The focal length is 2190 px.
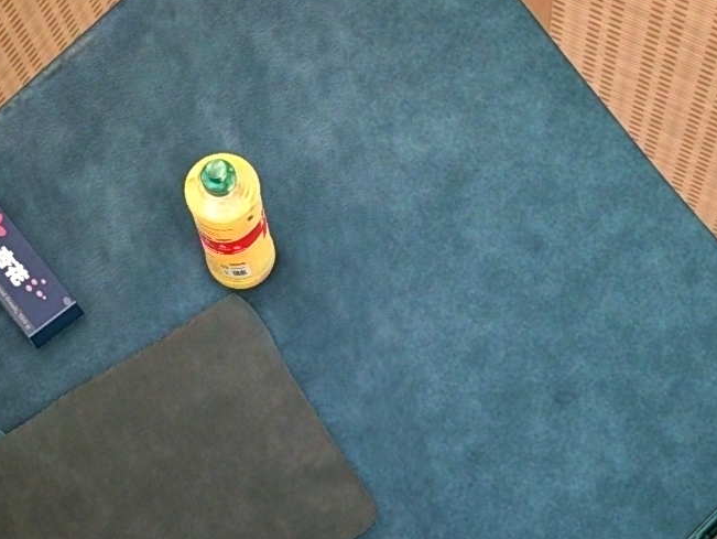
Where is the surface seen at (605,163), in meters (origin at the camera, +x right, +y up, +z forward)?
(0.221, 0.095, 1.968)

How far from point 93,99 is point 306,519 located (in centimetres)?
43.7

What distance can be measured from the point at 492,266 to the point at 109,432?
0.367m

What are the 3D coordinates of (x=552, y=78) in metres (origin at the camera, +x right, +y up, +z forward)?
(0.176, 0.173, 1.994)

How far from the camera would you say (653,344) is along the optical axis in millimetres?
1917

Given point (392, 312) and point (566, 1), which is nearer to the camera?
point (392, 312)

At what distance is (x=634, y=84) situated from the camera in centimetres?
232.0

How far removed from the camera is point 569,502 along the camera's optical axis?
1.878 m

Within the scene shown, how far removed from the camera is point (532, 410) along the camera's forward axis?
1903 mm

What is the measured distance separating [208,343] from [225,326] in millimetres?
21

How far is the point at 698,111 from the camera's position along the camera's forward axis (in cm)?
230.7

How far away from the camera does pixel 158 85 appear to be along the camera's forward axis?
200.5 centimetres

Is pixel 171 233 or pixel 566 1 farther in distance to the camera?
pixel 566 1

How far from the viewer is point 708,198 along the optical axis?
2518 mm

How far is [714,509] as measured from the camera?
6.146 feet

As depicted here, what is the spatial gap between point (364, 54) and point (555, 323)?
0.307 metres
